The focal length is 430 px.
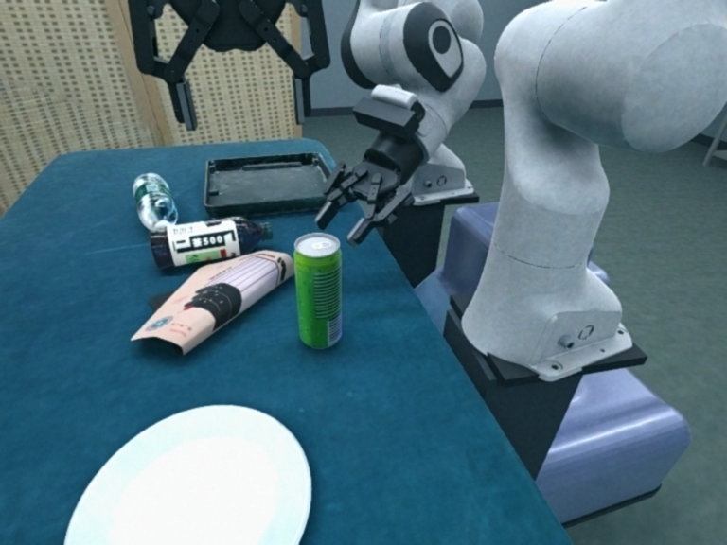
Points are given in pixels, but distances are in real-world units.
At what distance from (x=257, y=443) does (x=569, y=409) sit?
751mm

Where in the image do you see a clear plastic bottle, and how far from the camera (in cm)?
[151, 200], 78.0 cm

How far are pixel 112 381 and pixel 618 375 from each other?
104.4 cm

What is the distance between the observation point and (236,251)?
2.370ft

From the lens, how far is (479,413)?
19.36 inches

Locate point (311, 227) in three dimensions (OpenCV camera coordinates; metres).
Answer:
(-0.101, -0.088, 0.846)

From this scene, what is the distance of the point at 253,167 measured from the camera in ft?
3.515

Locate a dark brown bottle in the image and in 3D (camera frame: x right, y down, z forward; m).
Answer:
(217, 242), at (-0.238, -0.049, 0.703)

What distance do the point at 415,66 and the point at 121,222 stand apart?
63.0 centimetres

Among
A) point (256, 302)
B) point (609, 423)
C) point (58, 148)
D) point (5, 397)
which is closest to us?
point (5, 397)

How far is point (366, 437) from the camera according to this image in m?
0.461

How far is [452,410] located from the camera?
49.4 cm

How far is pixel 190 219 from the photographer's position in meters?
0.861

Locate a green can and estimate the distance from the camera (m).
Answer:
(311, 290), 0.509 m

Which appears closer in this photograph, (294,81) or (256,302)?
(294,81)

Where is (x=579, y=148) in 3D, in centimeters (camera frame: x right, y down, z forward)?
(23.2, -13.4, 46.3)

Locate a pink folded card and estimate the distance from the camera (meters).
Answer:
[234,293], 0.594 meters

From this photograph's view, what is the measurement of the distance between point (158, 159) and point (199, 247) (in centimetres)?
57.4

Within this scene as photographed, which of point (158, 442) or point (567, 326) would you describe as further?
point (567, 326)

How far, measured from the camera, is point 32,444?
1.458 ft

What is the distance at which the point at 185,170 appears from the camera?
42.17 inches
